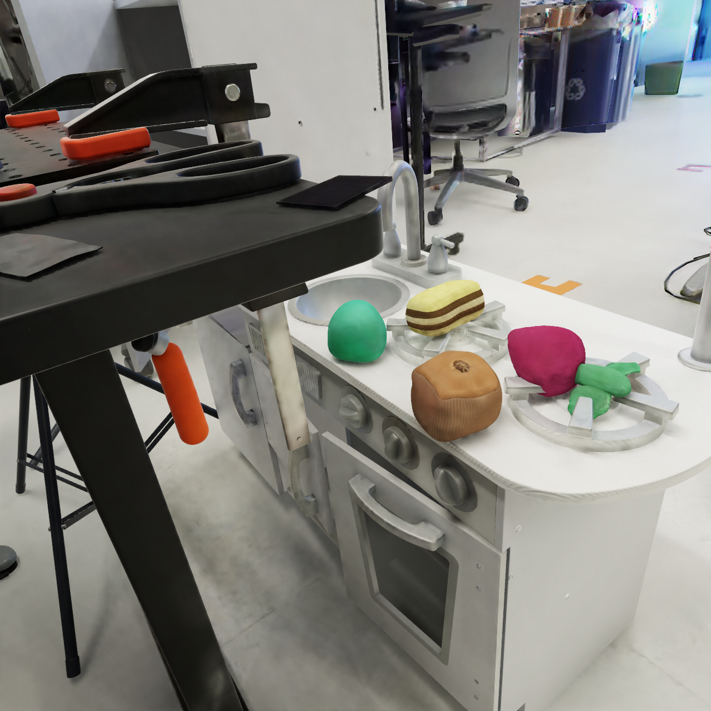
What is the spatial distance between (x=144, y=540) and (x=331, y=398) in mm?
257

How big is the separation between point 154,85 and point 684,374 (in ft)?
1.64

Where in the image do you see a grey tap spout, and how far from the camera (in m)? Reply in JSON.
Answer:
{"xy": [397, 171], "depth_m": 0.685}

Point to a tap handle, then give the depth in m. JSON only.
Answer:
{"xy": [436, 249], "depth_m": 0.739}

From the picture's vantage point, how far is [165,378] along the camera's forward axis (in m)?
0.33

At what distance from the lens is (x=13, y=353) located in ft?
0.45

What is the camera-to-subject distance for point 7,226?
0.20 m

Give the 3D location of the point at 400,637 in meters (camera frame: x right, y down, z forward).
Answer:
(0.057, 0.360, 0.704)

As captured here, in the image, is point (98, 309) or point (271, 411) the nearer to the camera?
point (98, 309)

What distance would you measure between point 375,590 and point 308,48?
2.325 feet

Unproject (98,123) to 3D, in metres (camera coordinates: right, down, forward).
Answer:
(-0.123, -0.111, 0.263)

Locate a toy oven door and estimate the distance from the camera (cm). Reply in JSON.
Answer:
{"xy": [388, 537], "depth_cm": 63.6}

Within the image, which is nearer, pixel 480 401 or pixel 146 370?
pixel 480 401

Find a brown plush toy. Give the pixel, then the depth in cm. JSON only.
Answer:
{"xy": [448, 411], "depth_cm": 43.7}

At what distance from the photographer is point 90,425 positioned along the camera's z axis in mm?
411

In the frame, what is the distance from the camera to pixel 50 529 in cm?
81.0

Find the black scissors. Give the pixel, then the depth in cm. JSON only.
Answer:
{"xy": [27, 203], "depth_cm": 20.5}

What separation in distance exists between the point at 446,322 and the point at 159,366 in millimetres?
320

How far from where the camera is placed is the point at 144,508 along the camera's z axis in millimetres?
465

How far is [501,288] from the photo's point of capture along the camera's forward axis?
72.9 cm

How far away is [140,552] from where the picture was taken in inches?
18.86

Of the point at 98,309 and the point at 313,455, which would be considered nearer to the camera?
the point at 98,309
